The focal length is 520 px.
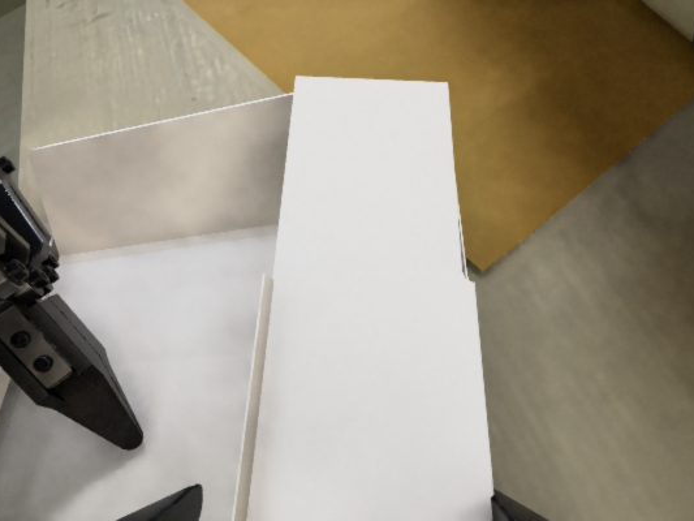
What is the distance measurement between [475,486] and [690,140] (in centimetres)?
14.9

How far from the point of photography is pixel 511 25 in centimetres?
23.4

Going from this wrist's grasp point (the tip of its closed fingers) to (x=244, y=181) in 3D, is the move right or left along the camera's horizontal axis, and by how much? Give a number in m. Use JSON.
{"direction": "left", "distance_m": 0.040}

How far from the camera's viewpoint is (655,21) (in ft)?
0.689

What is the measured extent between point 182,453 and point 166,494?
0.013m

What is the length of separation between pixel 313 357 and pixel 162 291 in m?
0.119

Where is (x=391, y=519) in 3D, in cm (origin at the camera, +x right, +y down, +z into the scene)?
(0.9, 5.4, 10.9)

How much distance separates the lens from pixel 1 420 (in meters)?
0.217

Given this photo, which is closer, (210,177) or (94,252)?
(210,177)

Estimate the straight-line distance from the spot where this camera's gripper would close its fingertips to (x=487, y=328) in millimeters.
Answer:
75

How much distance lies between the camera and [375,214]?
5.70 inches

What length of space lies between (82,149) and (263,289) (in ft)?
0.492

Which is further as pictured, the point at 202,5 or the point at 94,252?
the point at 202,5

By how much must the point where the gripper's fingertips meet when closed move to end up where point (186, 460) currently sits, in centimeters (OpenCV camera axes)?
(-5.4, 1.3, 5.6)

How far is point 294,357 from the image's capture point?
125 millimetres

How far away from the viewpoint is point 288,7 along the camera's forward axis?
29.4cm

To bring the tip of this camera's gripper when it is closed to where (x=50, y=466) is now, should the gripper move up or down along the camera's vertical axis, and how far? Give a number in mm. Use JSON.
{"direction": "down", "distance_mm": 21}

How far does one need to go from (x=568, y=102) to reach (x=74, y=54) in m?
0.306

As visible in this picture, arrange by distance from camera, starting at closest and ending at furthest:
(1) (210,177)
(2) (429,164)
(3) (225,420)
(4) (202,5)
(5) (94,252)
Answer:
(2) (429,164) < (3) (225,420) < (1) (210,177) < (5) (94,252) < (4) (202,5)

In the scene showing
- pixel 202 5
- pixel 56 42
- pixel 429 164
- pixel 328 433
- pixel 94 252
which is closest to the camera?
pixel 328 433

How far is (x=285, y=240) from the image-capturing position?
0.462 feet

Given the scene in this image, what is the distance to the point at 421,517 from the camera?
4.28 inches

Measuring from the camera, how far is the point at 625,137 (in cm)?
18.9

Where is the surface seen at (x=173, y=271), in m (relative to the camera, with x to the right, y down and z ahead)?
(-0.073, 0.005, 0.224)

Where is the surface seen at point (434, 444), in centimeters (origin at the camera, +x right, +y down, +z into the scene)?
(2.0, 4.1, 11.6)

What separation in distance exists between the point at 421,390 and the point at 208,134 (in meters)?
0.143

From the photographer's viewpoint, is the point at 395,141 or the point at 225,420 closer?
the point at 395,141
